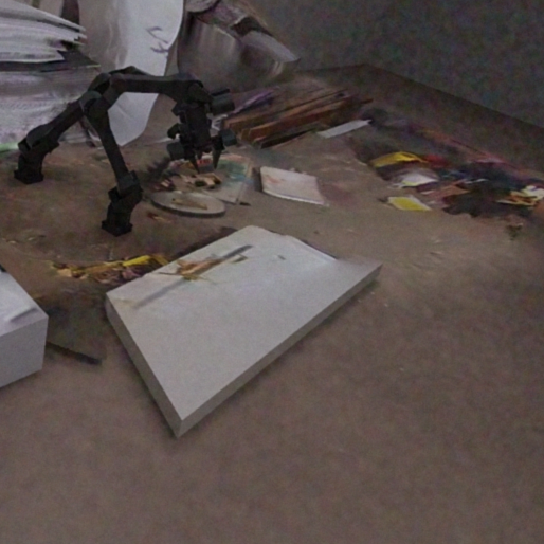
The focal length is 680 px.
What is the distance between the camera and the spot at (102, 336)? 1.4 m
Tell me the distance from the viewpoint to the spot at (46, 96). 2.2 m
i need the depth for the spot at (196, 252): 1.8 m
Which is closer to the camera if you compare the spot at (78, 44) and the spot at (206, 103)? the spot at (206, 103)
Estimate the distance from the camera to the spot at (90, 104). 1.6 m
